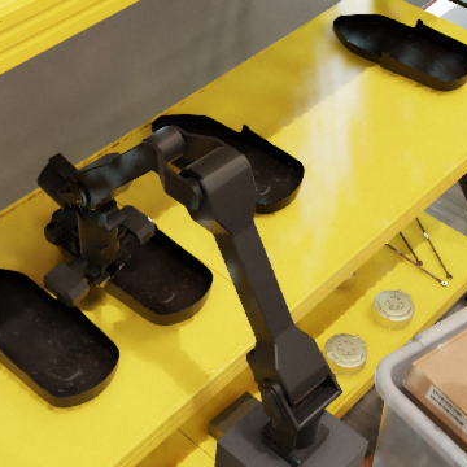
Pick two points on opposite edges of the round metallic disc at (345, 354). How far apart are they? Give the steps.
Real size ≈ 9.5 cm
Edge pixels: (345, 333), (345, 375)
Size in the image = 375 - 333 = 42 px
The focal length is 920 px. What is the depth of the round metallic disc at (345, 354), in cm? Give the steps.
Depth = focal length × real size / size in the image = 920 × 9.5 / 42 = 208.1 cm
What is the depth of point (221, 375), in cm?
138.8
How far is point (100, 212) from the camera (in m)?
1.263
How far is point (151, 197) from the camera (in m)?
1.649
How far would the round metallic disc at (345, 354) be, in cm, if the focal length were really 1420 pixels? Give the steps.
Depth = focal length × real size / size in the image = 1420 × 9.5 / 42 = 321.2 cm
